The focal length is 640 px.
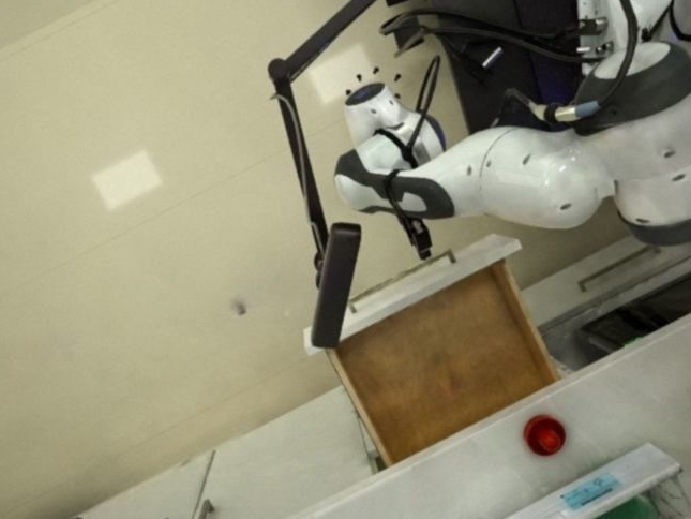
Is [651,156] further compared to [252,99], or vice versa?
[252,99]

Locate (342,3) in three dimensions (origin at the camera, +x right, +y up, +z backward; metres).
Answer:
(-0.010, 0.769, -1.926)

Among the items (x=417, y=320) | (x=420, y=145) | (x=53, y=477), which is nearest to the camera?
(x=420, y=145)

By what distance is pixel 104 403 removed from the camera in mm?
1996

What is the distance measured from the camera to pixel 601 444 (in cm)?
122.2

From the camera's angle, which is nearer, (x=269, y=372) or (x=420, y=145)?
(x=420, y=145)

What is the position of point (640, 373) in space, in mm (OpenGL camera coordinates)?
(557, -216, -1213)

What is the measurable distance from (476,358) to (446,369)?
0.222 feet

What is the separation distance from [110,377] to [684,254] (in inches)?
66.27

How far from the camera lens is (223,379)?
79.31 inches

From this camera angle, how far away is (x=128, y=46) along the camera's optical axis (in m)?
1.90

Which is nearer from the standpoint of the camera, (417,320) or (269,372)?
(417,320)

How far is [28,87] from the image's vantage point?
1.89m

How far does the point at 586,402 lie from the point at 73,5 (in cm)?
175.0

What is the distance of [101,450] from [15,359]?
1.286 feet

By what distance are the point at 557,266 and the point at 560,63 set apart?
100.3 cm

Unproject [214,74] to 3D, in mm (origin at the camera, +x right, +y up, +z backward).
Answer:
(-395, 558, -1920)

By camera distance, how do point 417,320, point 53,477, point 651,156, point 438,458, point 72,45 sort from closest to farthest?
1. point 651,156
2. point 438,458
3. point 417,320
4. point 72,45
5. point 53,477

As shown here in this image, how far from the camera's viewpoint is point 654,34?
3.167 feet

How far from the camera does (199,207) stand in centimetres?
195.6

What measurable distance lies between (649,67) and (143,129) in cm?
161.8

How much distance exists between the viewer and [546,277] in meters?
2.05

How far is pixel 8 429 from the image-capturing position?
6.507 ft
